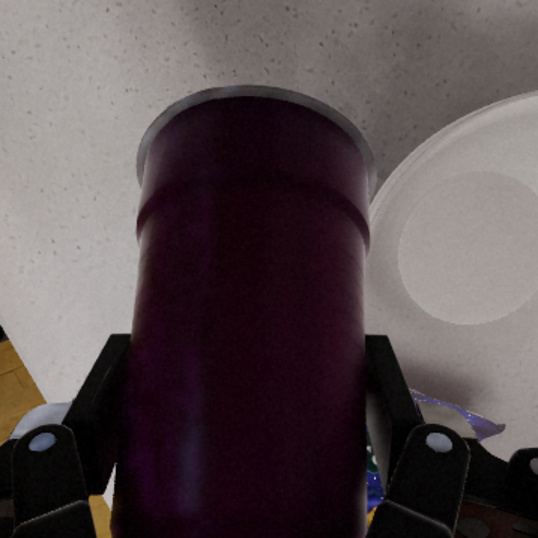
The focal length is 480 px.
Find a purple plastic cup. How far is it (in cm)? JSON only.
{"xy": [241, 423], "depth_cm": 9.8}
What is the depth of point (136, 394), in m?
0.112
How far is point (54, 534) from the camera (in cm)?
7.5
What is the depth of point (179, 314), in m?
0.115
